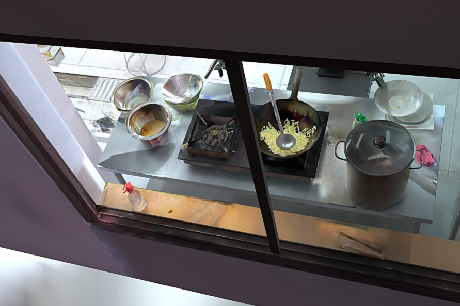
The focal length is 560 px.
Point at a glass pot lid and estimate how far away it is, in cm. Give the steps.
Pixel: (365, 152)
Opposite edges: (343, 148), (416, 148)
Span in the image = 416 - 343 = 73 px
Real span ≈ 31.4 cm
Depth = focal length × real span / span in the image = 560 × 31.4 / 73 = 240.9 cm
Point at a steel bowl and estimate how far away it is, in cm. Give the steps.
Pixel: (136, 89)
Opposite edges: (111, 105), (151, 82)
Span in the image = √((151 - 111)² + (105 - 82)²) = 46 px
Real span ≈ 27.6 cm
Depth = focal length × real span / span in the image = 560 × 27.6 / 46 = 336.0 cm
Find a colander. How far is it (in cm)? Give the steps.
Pixel: (185, 92)
Opposite edges: (162, 88), (202, 88)
Span in the image = 202 - 162 = 40 px
Real span ≈ 24.2 cm
Depth = focal length × real span / span in the image = 560 × 24.2 / 40 = 338.8 cm
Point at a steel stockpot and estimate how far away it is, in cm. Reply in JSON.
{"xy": [389, 190], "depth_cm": 260.6}
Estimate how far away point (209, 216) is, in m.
2.975
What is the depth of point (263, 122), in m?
2.930
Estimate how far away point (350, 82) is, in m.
3.727
